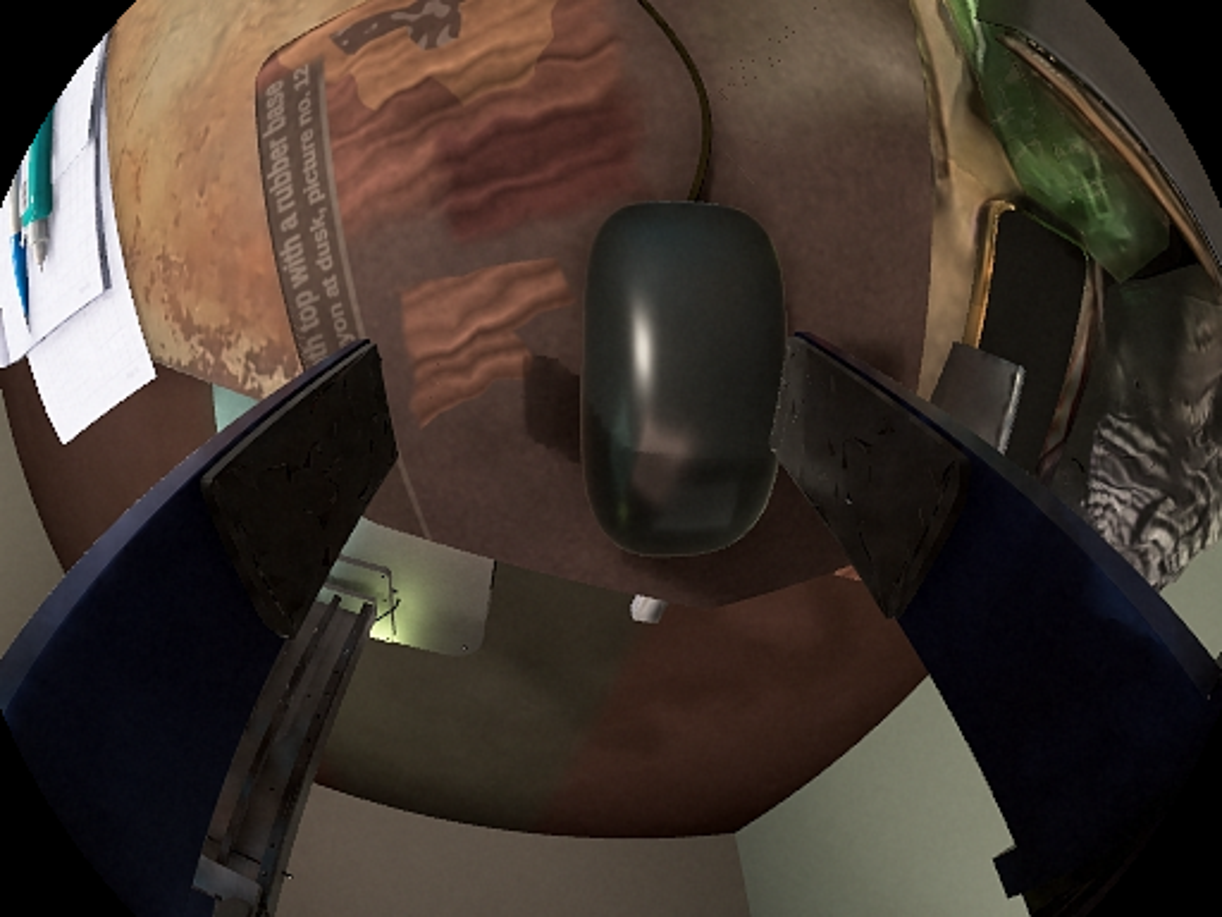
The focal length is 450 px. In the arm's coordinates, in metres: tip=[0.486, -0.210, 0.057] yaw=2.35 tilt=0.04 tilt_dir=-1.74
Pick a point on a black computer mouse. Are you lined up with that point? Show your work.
Black computer mouse: at (676, 466)
Spot straight below the gripper: (585, 349)
Error right in the image ≈ 0.023 m
Error up in the image ≈ -0.024 m
Image right, in the arm's axes = (cos(yaw), sin(yaw)) = (cos(2.35), sin(2.35)) = (-0.703, 0.711)
Image up, in the arm's axes = (-sin(yaw), cos(yaw)) = (-0.711, -0.703)
Move = error right · image right + error up · image up = 0.023 · (-0.703, 0.711) + (-0.024) · (-0.711, -0.703) = (0.001, 0.033) m
Target = tip + move = (0.486, -0.210) + (0.001, 0.033) = (0.487, -0.177) m
Distance to move = √(0.001² + 0.033²) = 0.033 m
Lined up (within 0.02 m)? 0.033 ≥ 0.02, so no
